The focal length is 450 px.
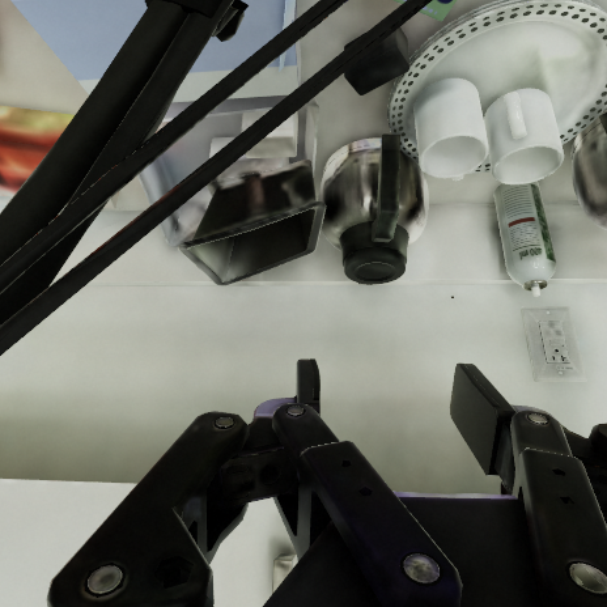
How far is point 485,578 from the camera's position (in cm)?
7.5

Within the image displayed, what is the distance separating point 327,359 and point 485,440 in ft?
1.914

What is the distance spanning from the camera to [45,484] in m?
0.357

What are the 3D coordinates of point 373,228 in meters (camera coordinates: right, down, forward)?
(0.094, -0.101, 0.600)

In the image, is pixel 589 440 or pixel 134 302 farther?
pixel 134 302

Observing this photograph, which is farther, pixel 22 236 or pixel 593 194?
pixel 593 194

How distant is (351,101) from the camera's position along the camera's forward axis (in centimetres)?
58.9

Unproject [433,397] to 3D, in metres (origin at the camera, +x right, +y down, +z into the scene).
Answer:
(0.197, 0.142, 0.682)

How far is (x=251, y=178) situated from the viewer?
24.42 inches

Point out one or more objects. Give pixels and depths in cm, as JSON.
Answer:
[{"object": "white mug", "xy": [513, 122], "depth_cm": 48.9}, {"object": "black container", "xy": [266, 221], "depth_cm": 56.8}, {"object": "thermos carafe", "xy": [366, 174], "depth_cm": 61.2}, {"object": "bottle", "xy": [537, 255], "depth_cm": 66.2}]

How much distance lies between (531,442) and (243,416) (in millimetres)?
619

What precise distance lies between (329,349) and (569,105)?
0.465m

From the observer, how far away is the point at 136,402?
71.7cm

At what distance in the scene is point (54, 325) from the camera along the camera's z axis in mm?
782

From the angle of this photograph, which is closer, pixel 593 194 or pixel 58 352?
pixel 593 194

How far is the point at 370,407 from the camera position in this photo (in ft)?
2.242

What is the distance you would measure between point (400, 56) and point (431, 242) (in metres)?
0.351

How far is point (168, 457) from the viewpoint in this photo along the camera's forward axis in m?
0.099
